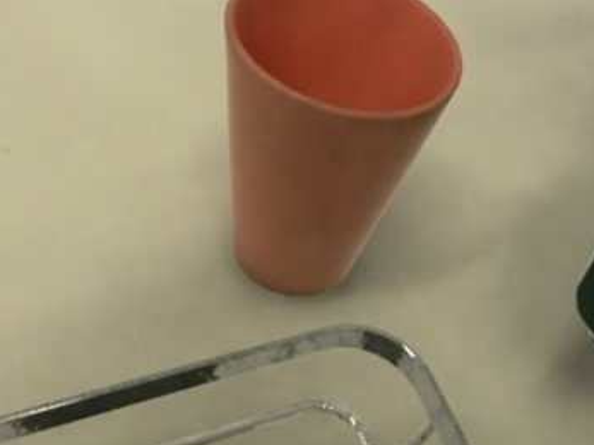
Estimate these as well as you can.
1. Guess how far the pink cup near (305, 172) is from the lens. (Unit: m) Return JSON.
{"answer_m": 0.26}
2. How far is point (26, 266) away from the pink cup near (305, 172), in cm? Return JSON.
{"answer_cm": 14}
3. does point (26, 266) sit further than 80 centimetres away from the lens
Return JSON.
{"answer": false}
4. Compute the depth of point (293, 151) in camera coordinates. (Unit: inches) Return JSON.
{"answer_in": 10}
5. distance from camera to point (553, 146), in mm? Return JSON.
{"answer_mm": 449}
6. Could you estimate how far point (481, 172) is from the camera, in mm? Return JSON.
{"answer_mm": 420}
